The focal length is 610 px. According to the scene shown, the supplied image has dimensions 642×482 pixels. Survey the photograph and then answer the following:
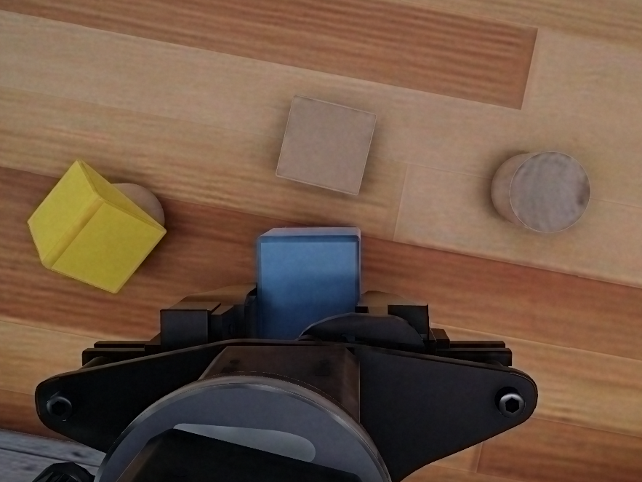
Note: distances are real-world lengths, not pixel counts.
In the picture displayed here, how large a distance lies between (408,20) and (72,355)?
190 mm

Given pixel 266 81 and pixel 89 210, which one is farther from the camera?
pixel 266 81

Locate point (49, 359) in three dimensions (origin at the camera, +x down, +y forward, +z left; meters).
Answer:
(0.048, 0.257, 0.111)

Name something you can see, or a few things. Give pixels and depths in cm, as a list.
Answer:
- yellow block (73,242): 20.1 cm
- wooden cube (339,152): 21.1 cm
- cylinder (546,182): 20.7 cm

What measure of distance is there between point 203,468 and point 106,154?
0.199m

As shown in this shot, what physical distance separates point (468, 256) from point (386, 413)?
0.425 feet

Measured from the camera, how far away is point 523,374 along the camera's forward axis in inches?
4.78

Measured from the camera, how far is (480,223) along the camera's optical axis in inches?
9.44

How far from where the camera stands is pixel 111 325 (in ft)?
0.833

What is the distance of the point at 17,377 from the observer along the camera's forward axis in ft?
0.849

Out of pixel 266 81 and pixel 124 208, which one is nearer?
pixel 124 208

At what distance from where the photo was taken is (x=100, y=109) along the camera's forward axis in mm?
244

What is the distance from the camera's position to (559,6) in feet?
0.750

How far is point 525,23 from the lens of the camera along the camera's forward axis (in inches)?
9.07

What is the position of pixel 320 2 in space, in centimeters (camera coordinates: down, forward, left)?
(-9.2, 23.4, 0.0)

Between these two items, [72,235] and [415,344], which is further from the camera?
[72,235]

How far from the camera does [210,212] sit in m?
0.246

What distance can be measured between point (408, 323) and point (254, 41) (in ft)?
0.491
